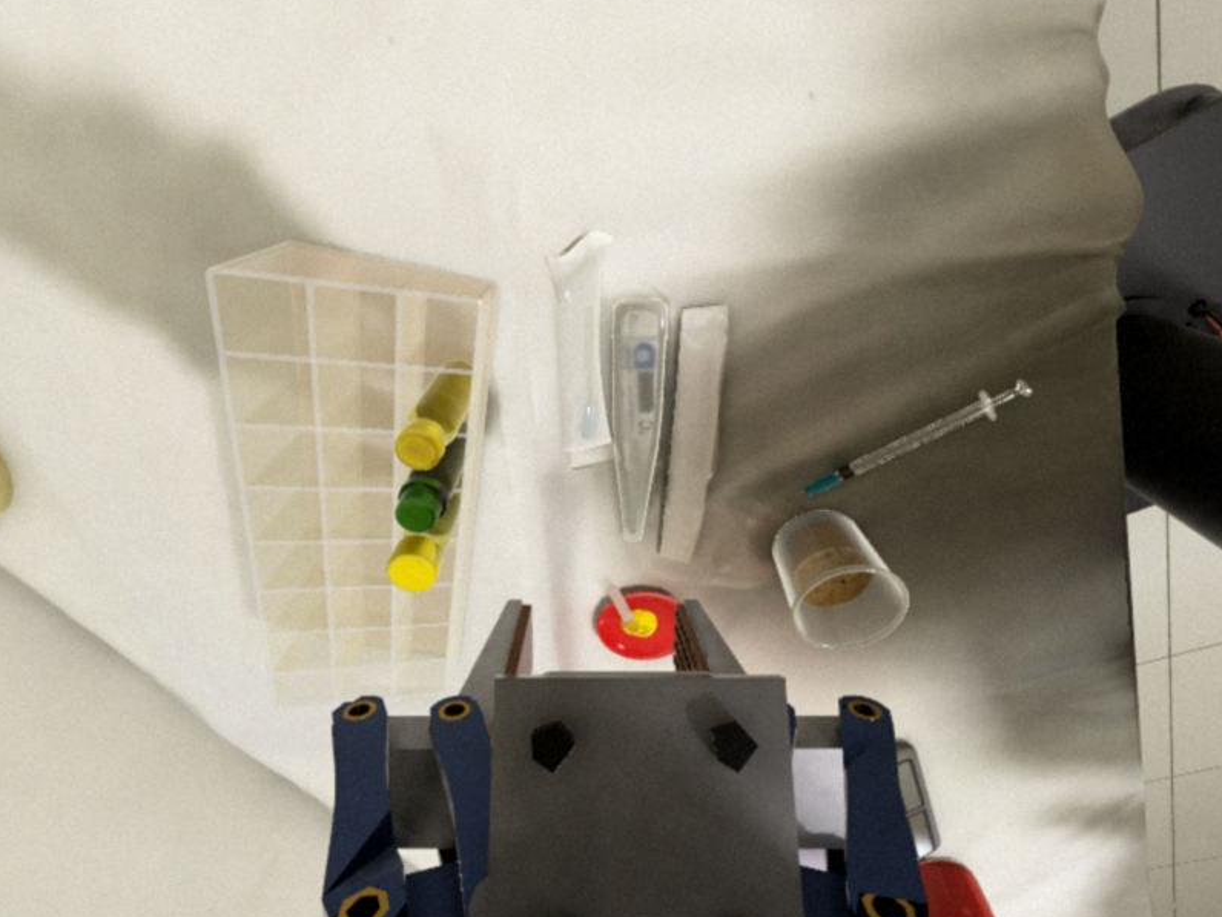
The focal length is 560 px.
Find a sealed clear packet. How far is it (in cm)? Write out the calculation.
Position in the image: (576, 417)
Opposite edges: (578, 242), (580, 468)
Apparent size = sqrt((580 - 578)^2 + (468 - 242)^2) = 226 px
True size ≈ 11.2 cm
Depth = focal length * true size / apparent size = 560 * 11.2 / 226 = 27.8 cm
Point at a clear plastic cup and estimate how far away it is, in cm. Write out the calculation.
Position in the image: (808, 538)
Opposite edges: (790, 617), (873, 549)
Apparent size = sqrt((873 - 790)^2 + (617 - 549)^2) = 107 px
True size ≈ 5.5 cm
Depth = focal length * true size / apparent size = 560 * 5.5 / 107 = 28.8 cm
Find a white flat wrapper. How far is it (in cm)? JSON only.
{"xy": [697, 354], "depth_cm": 26.7}
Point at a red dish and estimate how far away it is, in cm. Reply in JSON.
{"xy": [614, 630], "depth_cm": 36.8}
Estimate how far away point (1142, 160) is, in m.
0.554
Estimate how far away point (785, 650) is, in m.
0.376
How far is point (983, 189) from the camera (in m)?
0.228
